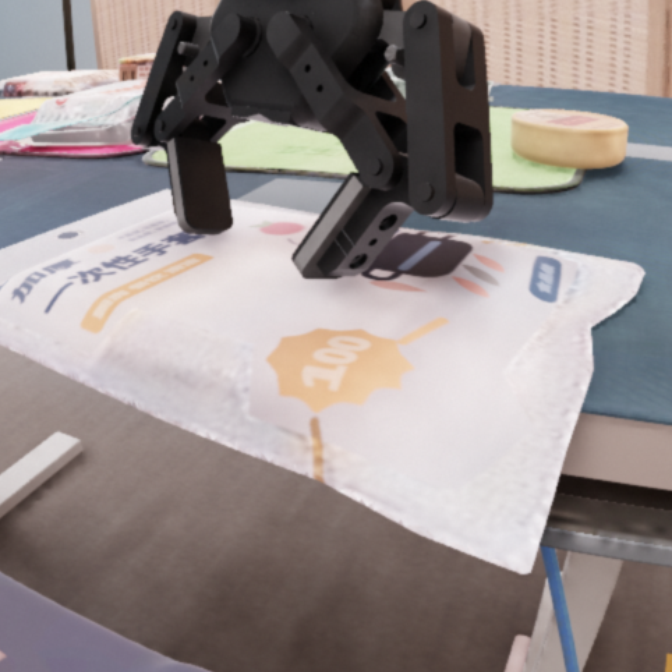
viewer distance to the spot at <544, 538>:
19.3 cm.
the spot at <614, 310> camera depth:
22.7 cm.
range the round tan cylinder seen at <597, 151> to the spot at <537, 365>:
24.6 cm.
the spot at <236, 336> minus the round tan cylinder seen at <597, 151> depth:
-19.7 cm.
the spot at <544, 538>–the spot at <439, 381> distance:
6.2 cm.
